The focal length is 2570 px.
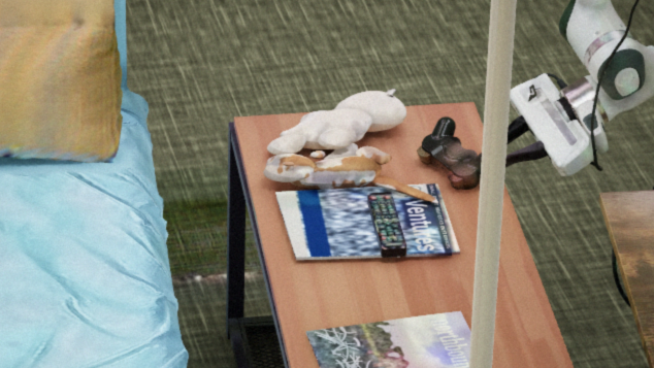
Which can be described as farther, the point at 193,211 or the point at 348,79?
the point at 348,79

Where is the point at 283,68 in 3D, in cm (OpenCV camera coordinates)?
(-9.7, -25.5, 567.4)

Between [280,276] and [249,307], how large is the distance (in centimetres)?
71.9

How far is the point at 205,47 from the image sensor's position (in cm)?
573.9

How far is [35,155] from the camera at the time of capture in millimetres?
4524

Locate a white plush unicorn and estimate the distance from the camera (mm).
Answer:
(337,125), 4502 mm

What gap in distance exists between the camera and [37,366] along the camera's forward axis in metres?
4.062

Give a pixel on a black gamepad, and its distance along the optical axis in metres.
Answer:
(440, 138), 4.499 metres

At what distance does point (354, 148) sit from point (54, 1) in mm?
592

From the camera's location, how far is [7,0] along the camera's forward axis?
4.525 metres

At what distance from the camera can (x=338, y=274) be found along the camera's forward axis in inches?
166.67

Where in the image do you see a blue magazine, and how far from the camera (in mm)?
(351, 234), 4310 mm

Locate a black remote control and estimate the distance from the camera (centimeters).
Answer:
(385, 236), 427.4 centimeters

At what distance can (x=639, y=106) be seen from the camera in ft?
18.307

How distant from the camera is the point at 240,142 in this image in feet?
14.956

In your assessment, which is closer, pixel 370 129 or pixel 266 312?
pixel 370 129

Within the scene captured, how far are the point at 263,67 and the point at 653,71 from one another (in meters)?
1.450

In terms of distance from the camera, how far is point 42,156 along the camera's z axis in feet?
14.853

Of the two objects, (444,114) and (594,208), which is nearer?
(444,114)

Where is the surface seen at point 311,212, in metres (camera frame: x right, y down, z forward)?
(-0.027, 0.049, 4.360)

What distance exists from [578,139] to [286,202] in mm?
511
